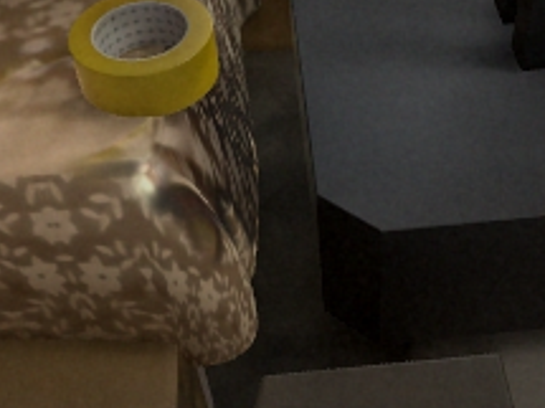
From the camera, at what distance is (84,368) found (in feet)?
2.55

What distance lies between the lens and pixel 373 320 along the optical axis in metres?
1.01

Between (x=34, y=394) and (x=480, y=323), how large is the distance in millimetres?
517

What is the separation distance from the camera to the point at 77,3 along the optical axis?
835 mm

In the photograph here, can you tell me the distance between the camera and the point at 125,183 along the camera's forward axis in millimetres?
689

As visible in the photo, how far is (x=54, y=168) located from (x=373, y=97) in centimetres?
45.4

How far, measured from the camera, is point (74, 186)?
2.270ft

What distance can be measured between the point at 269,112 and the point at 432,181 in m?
0.51

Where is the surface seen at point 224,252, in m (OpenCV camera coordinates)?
(-0.041, 0.041, 0.746)

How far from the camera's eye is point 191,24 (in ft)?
2.38

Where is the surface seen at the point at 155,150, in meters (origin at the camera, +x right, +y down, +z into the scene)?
(-0.091, -0.041, 0.695)

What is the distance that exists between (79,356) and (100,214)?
159 mm

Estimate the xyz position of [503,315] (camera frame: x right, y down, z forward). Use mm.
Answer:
(271, 131, 1005)

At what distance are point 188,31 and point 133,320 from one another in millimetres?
253

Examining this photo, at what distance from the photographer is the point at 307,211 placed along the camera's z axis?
4.074 feet

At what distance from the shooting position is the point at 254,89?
56.46 inches

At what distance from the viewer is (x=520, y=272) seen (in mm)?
947

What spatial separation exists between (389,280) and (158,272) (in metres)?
0.31
